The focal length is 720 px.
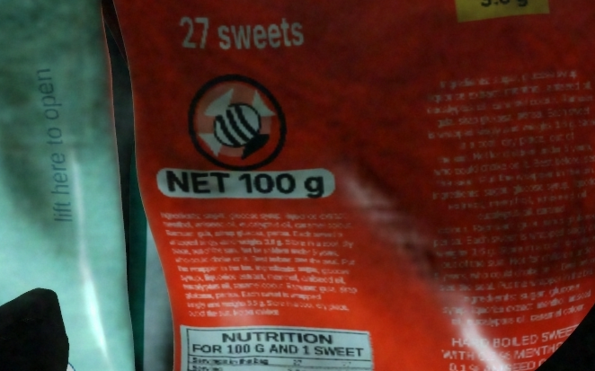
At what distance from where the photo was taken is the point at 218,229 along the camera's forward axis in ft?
0.474

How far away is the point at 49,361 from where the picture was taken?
0.102 meters

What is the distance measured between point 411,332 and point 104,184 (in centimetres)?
7.1

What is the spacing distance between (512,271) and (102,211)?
0.086 meters

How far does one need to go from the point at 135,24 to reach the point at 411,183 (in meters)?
0.060

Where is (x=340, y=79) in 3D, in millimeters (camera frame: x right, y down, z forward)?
(8, -20, 133)

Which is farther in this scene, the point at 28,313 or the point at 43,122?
the point at 43,122

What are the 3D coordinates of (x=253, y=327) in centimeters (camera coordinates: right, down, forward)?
(-0.9, 3.0, 15.2)

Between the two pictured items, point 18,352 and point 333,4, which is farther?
point 333,4

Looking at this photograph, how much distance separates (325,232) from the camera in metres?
0.140

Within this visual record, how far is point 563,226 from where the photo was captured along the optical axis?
0.138 metres

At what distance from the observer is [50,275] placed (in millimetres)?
157

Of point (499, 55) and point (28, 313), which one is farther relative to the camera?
point (499, 55)

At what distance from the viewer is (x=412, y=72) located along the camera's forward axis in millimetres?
134

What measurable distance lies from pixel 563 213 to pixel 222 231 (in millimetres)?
67

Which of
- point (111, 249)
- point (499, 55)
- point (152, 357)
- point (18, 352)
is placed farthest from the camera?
point (152, 357)

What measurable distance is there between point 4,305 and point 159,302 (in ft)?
0.262

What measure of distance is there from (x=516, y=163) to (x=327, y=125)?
0.037 metres

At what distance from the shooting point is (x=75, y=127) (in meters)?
0.148

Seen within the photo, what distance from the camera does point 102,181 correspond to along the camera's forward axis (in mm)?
153

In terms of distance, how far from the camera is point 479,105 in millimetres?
134

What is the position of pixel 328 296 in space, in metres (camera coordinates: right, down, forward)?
(0.006, 0.023, 0.146)

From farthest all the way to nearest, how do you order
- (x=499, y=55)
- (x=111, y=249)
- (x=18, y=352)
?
(x=111, y=249) → (x=499, y=55) → (x=18, y=352)
